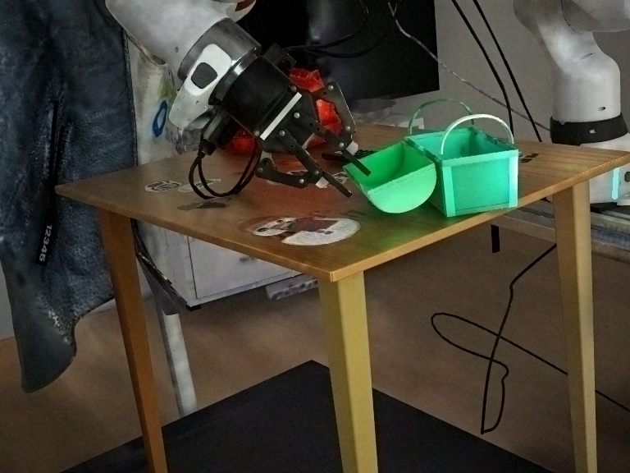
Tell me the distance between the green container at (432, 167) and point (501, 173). 0.07 m
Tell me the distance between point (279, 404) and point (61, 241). 0.52 m
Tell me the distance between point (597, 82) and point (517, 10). 0.19 m
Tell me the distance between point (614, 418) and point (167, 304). 1.36 m
